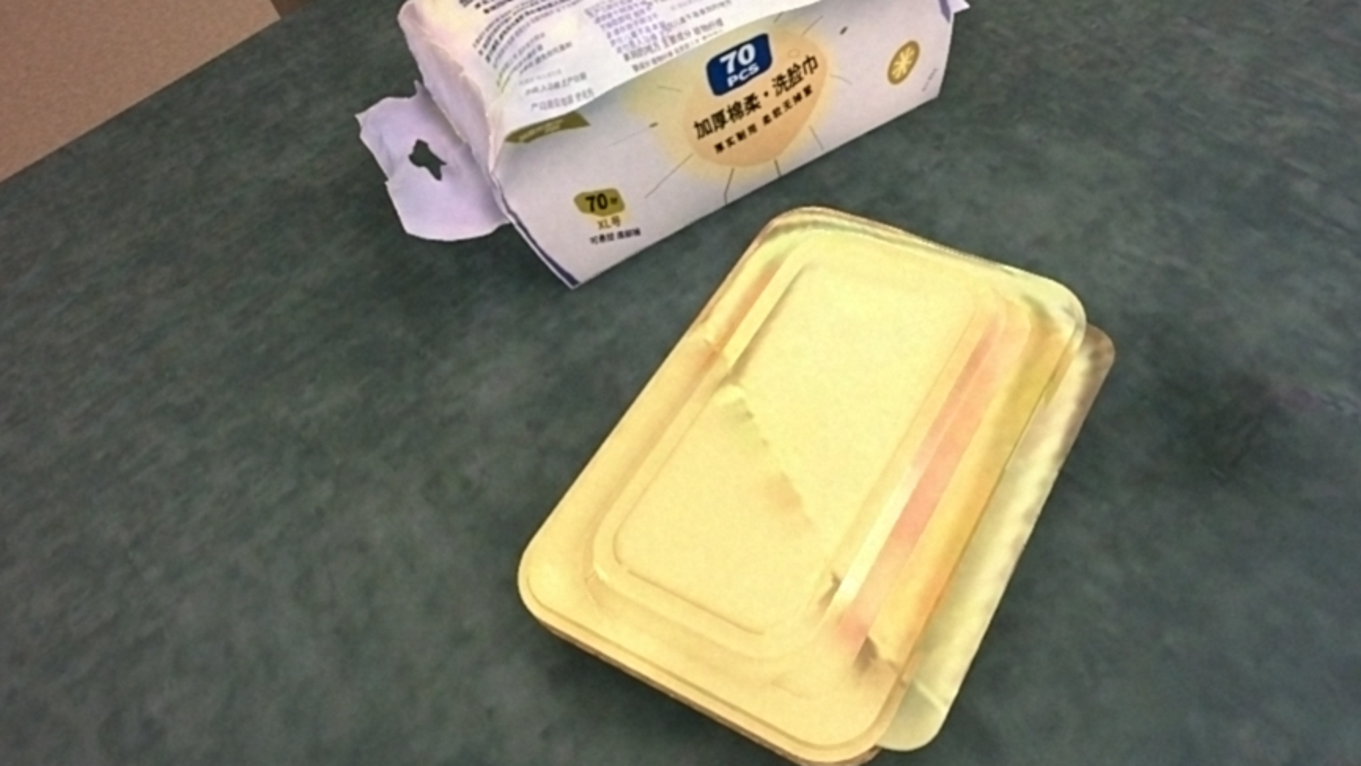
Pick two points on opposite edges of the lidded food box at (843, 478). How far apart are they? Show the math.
Real span ≈ 14.2 cm
Edge pixels: (653, 376), (1013, 569)
Apparent span = √((1013 − 653)² + (569 − 376)²) = 408 px
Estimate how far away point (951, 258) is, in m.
0.390
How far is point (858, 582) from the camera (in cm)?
31.7
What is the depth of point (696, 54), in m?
0.417
